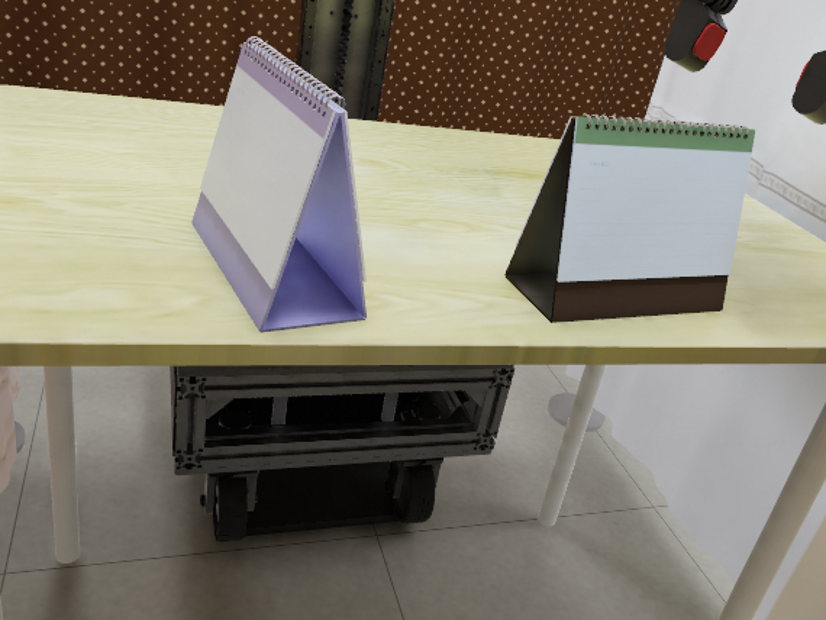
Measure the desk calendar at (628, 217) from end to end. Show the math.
Physical size ≈ 17.1 cm
Opposite edges: (621, 318), (636, 117)
Size in pixels = sqrt((636 - 621)^2 + (318 - 117)^2) = 202 px
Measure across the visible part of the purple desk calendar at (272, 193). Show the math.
Physical size ≈ 23.9 cm
Opposite edges: (254, 36), (288, 330)
Size in pixels = sqrt((288 - 254)^2 + (330 - 36)^2) = 296 px
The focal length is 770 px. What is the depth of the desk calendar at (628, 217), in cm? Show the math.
Distance from the camera = focal length * physical size / size in pixels = 770 * 17.1 / 202 = 65.2 cm
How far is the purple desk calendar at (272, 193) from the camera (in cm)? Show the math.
Distance from the camera = focal length * physical size / size in pixels = 770 * 23.9 / 296 = 62.2 cm
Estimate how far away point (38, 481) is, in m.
1.373
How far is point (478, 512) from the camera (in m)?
1.501
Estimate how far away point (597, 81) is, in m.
2.522
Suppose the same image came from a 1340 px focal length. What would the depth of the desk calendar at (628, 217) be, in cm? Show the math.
Distance from the camera = focal length * physical size / size in pixels = 1340 * 17.1 / 202 = 113.4 cm
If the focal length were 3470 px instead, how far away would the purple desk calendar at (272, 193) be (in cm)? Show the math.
Distance from the camera = focal length * physical size / size in pixels = 3470 * 23.9 / 296 = 280.2 cm
